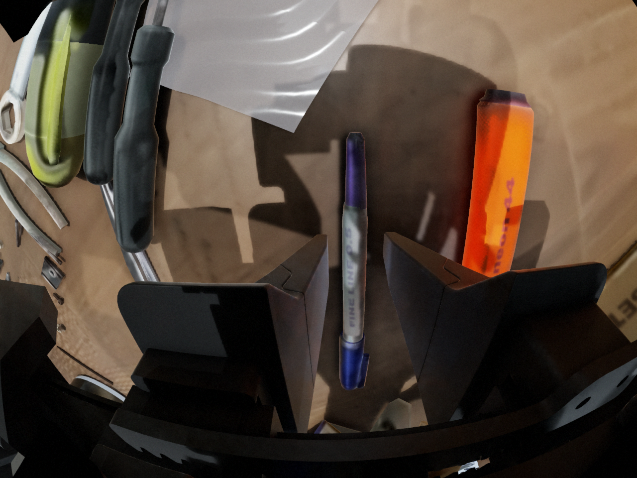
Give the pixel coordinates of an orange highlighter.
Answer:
(508,124)

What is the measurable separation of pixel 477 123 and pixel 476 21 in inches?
1.68

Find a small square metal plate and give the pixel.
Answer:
(49,273)

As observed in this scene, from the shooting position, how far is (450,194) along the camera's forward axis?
0.11m

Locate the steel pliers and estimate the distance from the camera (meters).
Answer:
[36,185], 0.102 meters

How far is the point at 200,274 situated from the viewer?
0.427ft

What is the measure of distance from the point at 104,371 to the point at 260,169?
0.780ft

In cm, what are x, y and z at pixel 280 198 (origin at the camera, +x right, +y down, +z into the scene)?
(-1.5, -1.6, 11.2)

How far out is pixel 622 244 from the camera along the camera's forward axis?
4.56 inches

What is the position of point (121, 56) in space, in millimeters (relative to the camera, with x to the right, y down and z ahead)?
(-75, -70, 75)

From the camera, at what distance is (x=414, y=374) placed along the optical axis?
0.16 metres

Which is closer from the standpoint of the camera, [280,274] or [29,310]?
[29,310]

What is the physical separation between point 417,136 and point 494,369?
8.4cm

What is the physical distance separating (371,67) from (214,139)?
6.5 cm

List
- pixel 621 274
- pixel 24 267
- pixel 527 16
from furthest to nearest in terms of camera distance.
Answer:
pixel 24 267, pixel 621 274, pixel 527 16

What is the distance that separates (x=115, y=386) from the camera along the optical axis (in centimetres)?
19.6

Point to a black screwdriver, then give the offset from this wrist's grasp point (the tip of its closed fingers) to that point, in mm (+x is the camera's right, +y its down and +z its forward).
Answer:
[130, 151], offset (-83, -35, -28)

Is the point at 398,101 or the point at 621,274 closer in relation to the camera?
the point at 398,101

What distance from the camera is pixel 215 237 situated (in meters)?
0.12

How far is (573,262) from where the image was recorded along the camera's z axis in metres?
0.12

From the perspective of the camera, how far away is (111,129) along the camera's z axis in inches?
3.40

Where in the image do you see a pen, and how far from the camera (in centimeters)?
(353, 239), 10.9 centimeters
